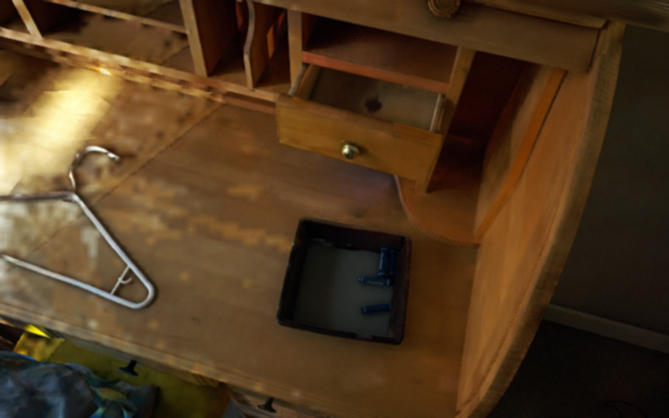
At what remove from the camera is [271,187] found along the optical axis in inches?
32.30

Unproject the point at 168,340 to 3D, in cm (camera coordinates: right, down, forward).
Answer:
(-22.9, 18.1, 67.8)

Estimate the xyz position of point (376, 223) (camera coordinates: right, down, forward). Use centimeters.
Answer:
(6.8, 2.3, 79.3)

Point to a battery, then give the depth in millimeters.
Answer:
(385, 265), 736 millimeters

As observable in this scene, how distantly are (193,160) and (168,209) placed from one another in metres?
0.103

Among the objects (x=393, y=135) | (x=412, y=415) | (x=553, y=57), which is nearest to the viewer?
(x=553, y=57)

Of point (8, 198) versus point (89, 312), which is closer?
point (89, 312)

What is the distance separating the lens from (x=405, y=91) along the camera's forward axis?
714mm

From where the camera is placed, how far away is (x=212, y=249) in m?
0.755

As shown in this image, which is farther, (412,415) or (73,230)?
(73,230)

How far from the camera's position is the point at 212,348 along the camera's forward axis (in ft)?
2.214

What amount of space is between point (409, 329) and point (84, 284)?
47.2 centimetres

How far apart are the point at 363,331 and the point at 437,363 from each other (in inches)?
4.35

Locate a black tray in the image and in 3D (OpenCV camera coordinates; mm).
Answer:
(320, 290), at (-20, 121, 726)

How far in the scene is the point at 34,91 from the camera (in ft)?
2.985

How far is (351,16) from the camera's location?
1.660 ft

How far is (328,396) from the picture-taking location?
649 mm

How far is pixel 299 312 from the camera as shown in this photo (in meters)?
0.706

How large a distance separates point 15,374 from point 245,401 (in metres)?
0.343

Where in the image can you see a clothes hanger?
(132, 266)
